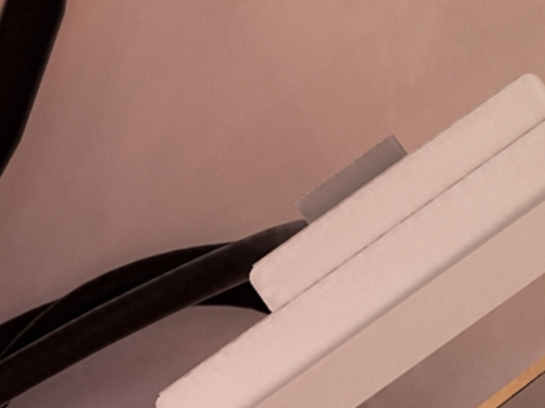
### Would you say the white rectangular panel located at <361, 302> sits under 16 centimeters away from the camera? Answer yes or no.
no

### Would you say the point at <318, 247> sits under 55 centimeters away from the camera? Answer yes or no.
yes

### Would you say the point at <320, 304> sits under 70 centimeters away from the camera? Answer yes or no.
yes

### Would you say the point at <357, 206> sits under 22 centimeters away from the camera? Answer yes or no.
no

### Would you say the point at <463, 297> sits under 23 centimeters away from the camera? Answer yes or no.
no

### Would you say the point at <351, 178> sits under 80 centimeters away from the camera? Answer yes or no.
yes

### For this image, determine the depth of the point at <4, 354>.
Around 71.9 centimeters.

